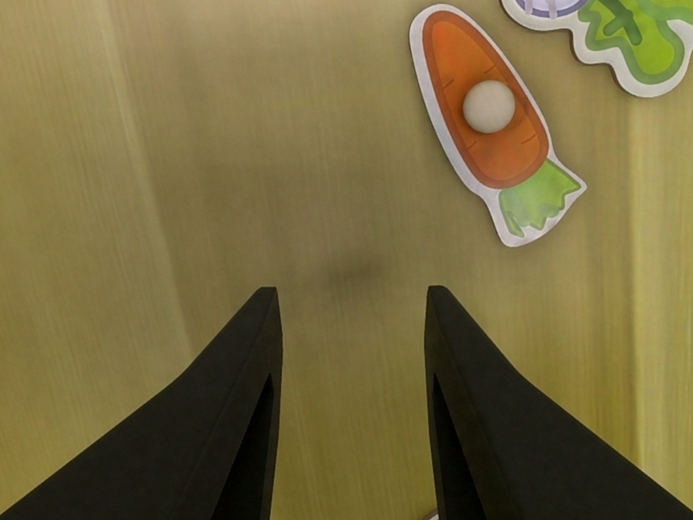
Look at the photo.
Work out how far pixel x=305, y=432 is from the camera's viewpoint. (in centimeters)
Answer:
22.3
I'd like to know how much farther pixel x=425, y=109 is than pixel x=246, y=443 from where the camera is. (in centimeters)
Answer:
8.8
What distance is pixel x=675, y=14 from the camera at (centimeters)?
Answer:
18.0
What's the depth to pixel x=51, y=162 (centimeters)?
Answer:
19.9
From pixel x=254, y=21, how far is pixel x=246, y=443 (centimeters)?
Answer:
12.5
